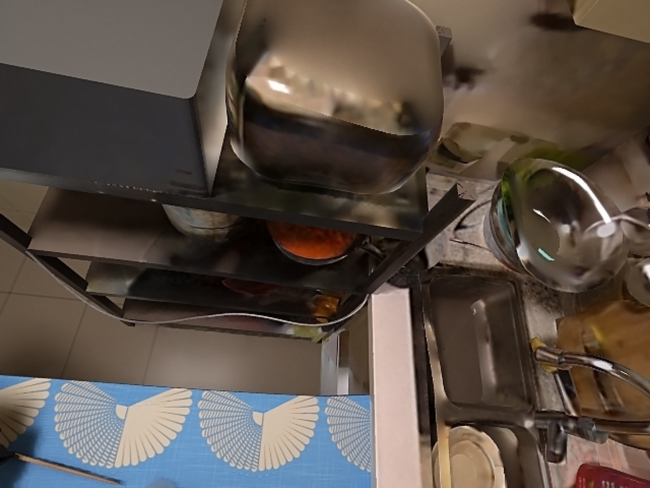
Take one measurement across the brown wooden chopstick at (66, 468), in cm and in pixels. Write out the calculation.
True size ≈ 19.8 cm
Edge pixels: (12, 454), (118, 483)
Size in pixels = √((118 − 12)² + (483 − 454)²) = 110 px
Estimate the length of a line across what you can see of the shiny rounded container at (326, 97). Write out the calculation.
True size ≈ 26.4 cm
Edge pixels: (225, 97), (443, 97)
Size in pixels = 443 − 225 = 218 px
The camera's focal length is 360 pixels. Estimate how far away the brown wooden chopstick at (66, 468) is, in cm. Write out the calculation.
Depth = focal length × true size / size in pixels = 360 × 19.8 / 110 = 64.8 cm
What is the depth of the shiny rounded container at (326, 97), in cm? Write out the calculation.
Depth = focal length × true size / size in pixels = 360 × 26.4 / 218 = 43.6 cm
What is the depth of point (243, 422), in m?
0.78
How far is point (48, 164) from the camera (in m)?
0.47
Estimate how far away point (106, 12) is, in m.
0.39
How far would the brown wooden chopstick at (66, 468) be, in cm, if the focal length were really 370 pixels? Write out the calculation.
Depth = focal length × true size / size in pixels = 370 × 19.8 / 110 = 66.6 cm
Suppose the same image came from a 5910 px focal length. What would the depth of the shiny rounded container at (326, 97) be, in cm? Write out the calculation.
Depth = focal length × true size / size in pixels = 5910 × 26.4 / 218 = 715.7 cm
